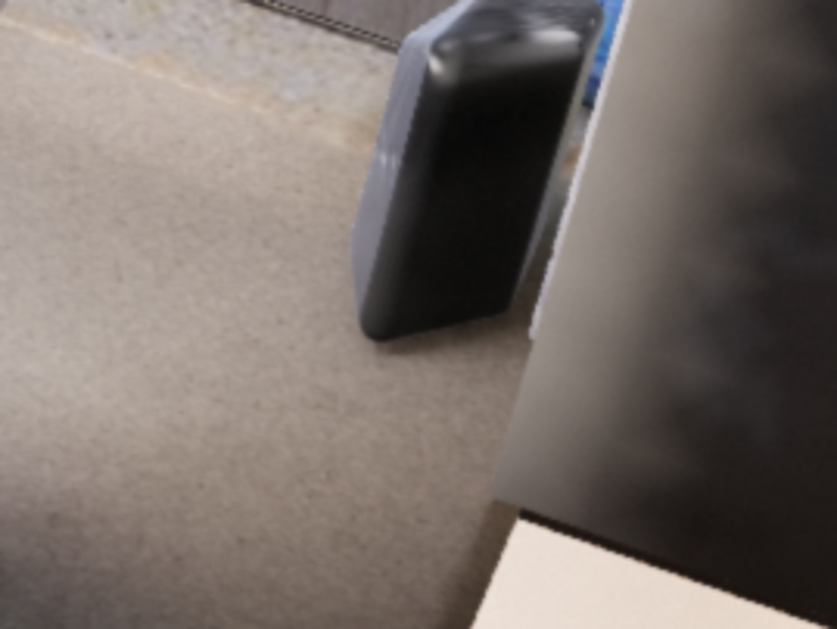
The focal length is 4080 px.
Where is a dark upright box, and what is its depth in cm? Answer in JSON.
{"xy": [468, 144], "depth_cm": 486.3}
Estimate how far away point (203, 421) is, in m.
4.932
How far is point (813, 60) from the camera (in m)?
4.310
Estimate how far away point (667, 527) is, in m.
4.802
